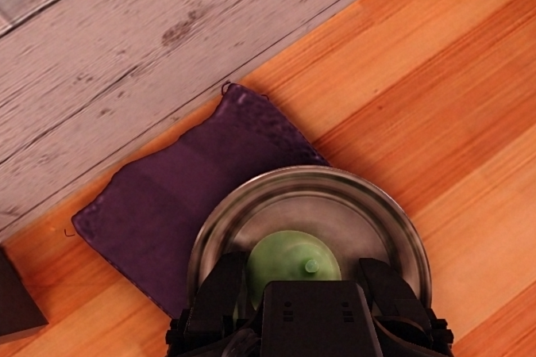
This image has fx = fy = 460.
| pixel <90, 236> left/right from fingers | left 98 millimeters |
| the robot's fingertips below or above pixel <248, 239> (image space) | below |
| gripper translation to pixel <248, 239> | left 24 millimeters / up 12 millimeters / forward 16 millimeters |
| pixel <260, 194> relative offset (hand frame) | left 18 millimeters / up 34 millimeters / forward 16 millimeters |
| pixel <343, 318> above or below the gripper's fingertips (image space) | below |
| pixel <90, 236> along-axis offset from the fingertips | 16 millimeters |
